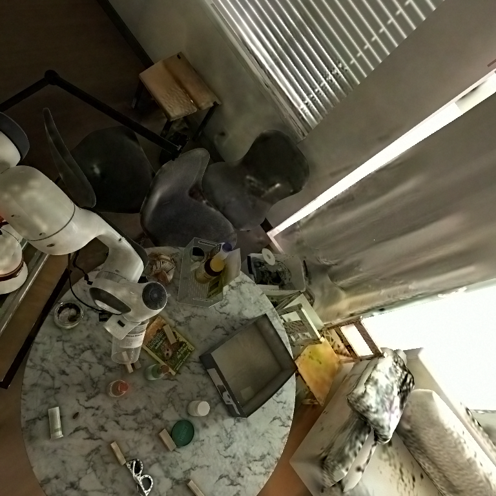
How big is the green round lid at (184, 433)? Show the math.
Real size ≈ 8.5 cm
Endpoints: (171, 433), (194, 433)
Size in the image = 194 - 171 = 23 px
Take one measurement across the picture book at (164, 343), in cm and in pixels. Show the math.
Real size ≈ 18.9 cm
Endpoints: (147, 328), (184, 361)
Size in the image = √((184 - 147)² + (361 - 328)²) = 50 px
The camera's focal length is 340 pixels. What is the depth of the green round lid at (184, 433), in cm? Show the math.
Depth = focal length × real size / size in the image = 340 × 8.5 / 23 = 125.7 cm
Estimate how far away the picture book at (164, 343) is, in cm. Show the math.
Depth = focal length × real size / size in the image = 340 × 18.9 / 50 = 128.5 cm
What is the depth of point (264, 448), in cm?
136.7
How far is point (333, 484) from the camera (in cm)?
184.4
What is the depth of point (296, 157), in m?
2.086
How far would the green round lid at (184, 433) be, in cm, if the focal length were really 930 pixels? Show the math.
Depth = focal length × real size / size in the image = 930 × 8.5 / 23 = 343.7 cm
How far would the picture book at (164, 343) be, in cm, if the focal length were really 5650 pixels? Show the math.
Depth = focal length × real size / size in the image = 5650 × 18.9 / 50 = 2135.7 cm
